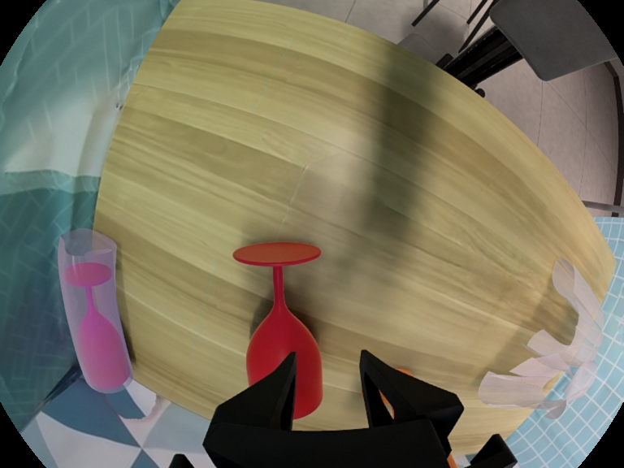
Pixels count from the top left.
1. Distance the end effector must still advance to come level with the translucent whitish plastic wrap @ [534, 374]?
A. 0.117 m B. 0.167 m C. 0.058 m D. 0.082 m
D. 0.082 m
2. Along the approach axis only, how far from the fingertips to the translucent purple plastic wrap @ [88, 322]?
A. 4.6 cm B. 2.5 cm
A. 4.6 cm
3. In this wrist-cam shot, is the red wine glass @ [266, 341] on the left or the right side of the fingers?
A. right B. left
B. left
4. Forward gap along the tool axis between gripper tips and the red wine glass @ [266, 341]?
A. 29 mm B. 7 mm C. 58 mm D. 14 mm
C. 58 mm
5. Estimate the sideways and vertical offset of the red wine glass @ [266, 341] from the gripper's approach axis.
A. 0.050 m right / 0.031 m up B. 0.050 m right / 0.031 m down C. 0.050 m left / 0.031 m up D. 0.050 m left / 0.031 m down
D. 0.050 m left / 0.031 m down
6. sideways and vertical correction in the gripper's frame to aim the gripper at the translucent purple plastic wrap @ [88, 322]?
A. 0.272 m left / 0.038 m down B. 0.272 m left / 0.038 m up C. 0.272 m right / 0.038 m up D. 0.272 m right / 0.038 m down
A. 0.272 m left / 0.038 m down
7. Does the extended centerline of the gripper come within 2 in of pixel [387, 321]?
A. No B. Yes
A. No
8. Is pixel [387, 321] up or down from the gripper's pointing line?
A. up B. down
B. down
